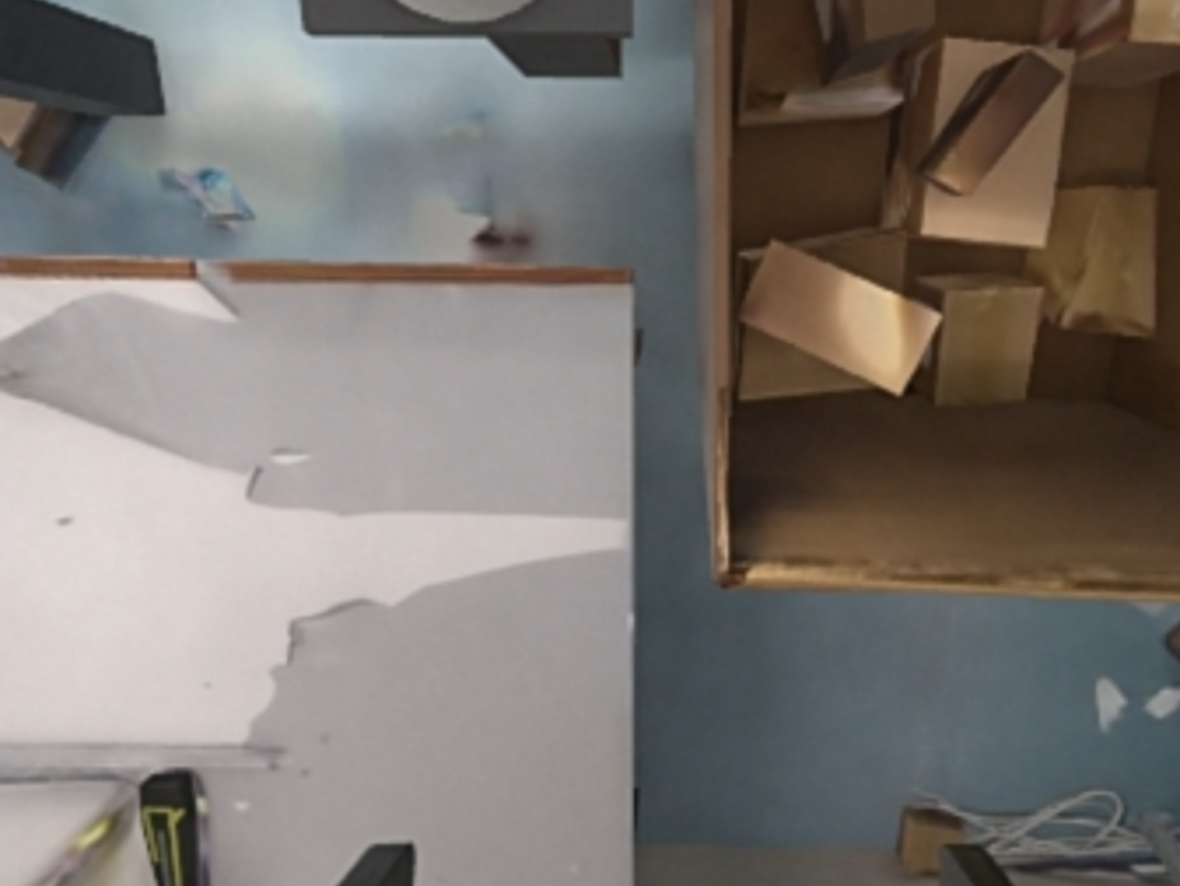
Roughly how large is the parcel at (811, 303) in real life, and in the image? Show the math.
Actual span ≈ 17.6 cm
Endpoints: (753, 277), (920, 354)
Span in pixels = √((920 - 753)² + (354 - 277)²) = 184 px
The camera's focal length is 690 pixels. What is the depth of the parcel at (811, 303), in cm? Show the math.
Depth = focal length × actual span / span in pixels = 690 × 17.6 / 184 = 66.0 cm
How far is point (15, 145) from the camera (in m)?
1.076
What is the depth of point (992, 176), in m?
0.763
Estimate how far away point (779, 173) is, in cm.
90.8
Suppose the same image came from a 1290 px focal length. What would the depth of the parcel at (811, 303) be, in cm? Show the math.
Depth = focal length × actual span / span in pixels = 1290 × 17.6 / 184 = 123.4 cm
